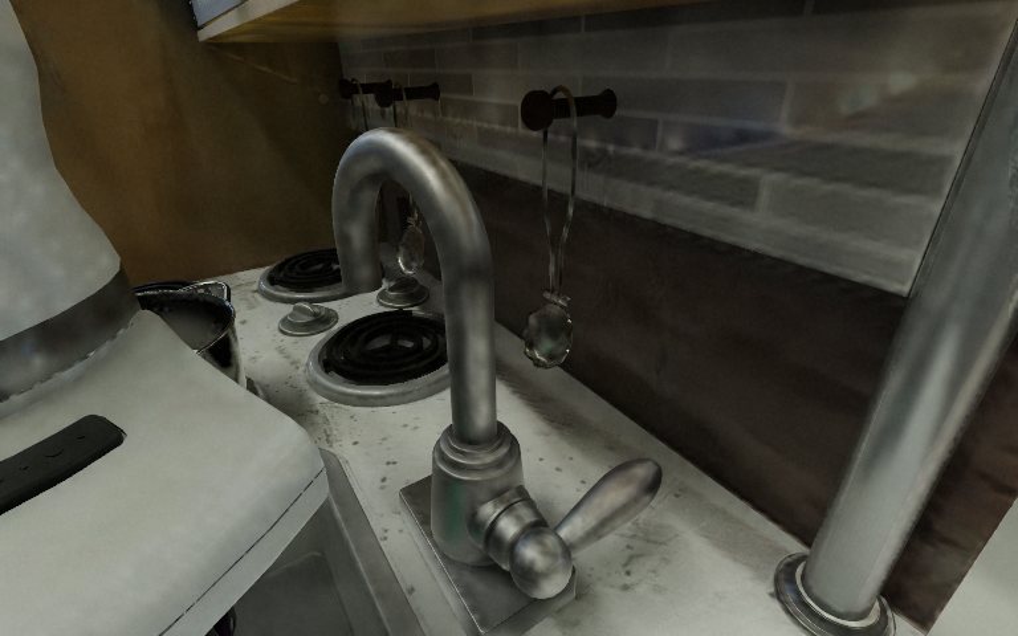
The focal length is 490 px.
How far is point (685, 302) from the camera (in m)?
0.267
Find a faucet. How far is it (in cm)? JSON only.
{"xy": [472, 357], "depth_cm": 18.5}
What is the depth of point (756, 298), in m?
0.231
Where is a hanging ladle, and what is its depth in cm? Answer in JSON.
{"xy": [554, 321], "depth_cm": 28.8}
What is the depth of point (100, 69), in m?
0.450
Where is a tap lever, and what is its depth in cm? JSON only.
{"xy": [540, 567], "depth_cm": 18.4}
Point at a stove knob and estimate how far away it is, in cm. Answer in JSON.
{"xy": [301, 314], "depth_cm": 45.5}
